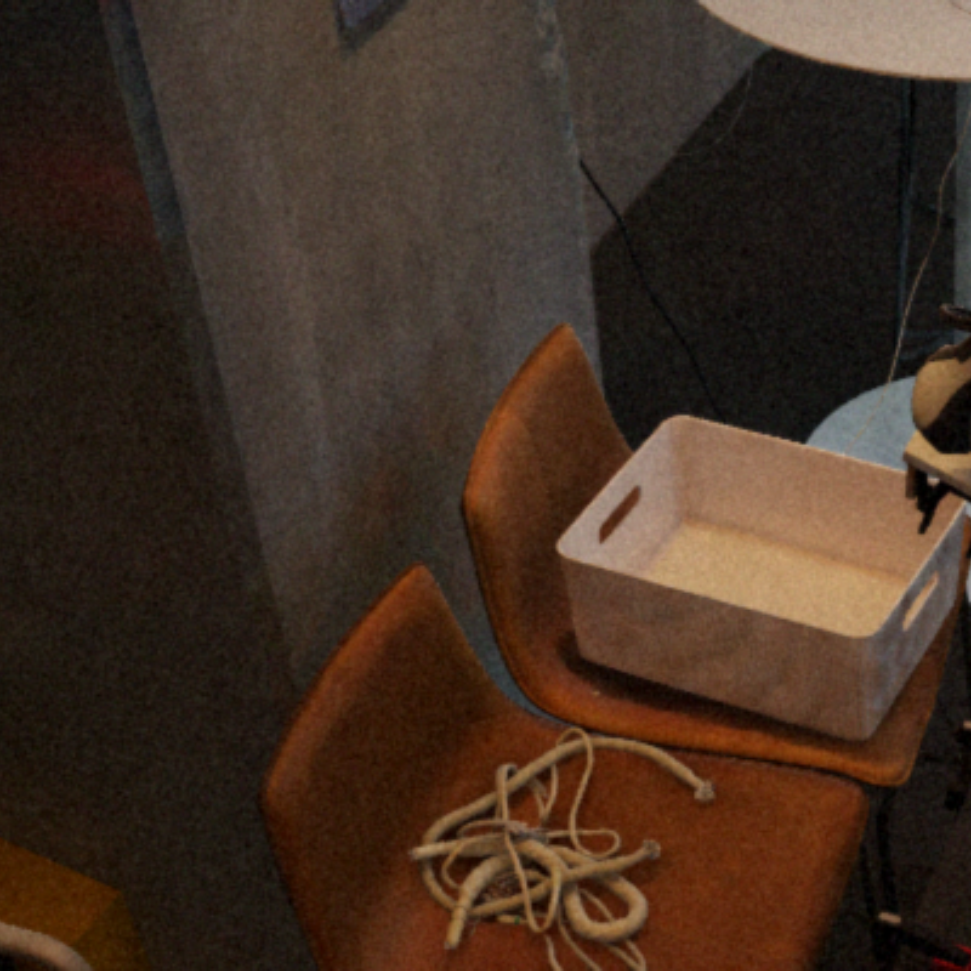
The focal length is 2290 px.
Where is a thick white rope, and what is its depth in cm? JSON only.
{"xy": [588, 926], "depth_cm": 231.8}
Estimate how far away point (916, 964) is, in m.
2.205
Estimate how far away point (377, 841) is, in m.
2.307
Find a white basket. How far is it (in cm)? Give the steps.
Location: (831, 622)
Endpoints: (580, 517), (941, 625)
Size in pixels = √((941 − 580)² + (625 − 517)²) = 377 px
Real size ≈ 42.1 cm
Depth = focal length × real size ÷ size in pixels = 2290 × 42.1 ÷ 377 = 255.7 cm
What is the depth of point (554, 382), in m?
2.609
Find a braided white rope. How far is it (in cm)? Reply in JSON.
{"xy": [688, 778], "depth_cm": 243.6}
